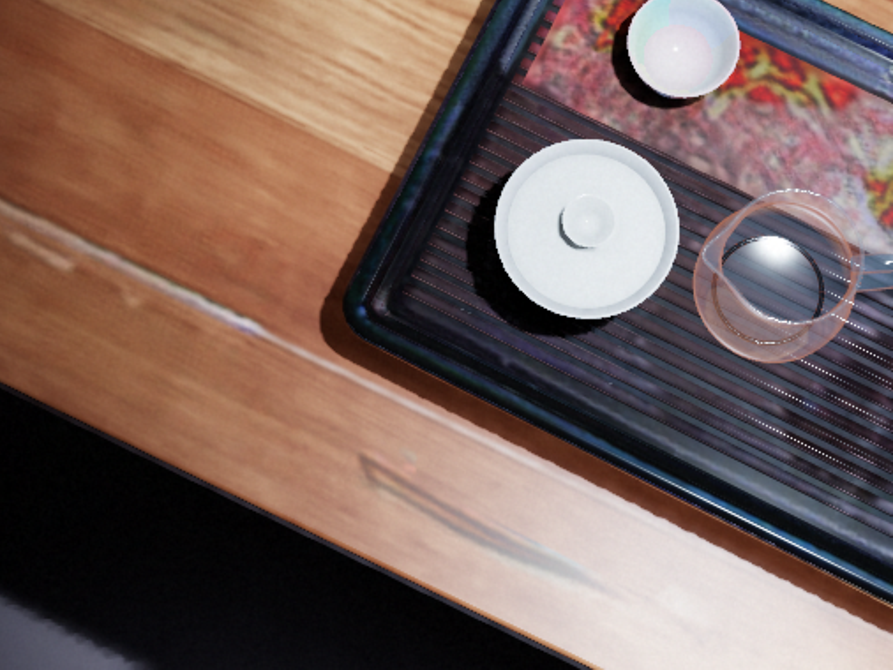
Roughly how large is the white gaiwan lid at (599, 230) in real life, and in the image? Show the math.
Actual size ≈ 7.7 cm
Edges: (506, 230), (665, 230)
Size in pixels = 665 - 506 = 159 px
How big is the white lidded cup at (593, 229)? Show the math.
Actual size ≈ 9.0 cm
Edges: (494, 229), (679, 229)
Size in pixels = 679 - 494 = 185 px
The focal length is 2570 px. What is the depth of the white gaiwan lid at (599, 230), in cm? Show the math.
Distance from the camera = focal length * actual size / size in pixels = 2570 * 7.7 / 159 = 124.5 cm
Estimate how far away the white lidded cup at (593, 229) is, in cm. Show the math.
Distance from the camera = focal length * actual size / size in pixels = 2570 * 9.0 / 185 = 125.0 cm
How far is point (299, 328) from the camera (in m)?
1.341
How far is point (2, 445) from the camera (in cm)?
201.6
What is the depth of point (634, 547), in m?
1.314
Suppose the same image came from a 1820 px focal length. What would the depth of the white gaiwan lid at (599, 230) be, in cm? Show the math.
Distance from the camera = focal length * actual size / size in pixels = 1820 * 7.7 / 159 = 88.1 cm
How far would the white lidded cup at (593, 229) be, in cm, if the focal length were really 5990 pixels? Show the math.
Distance from the camera = focal length * actual size / size in pixels = 5990 * 9.0 / 185 = 291.4 cm
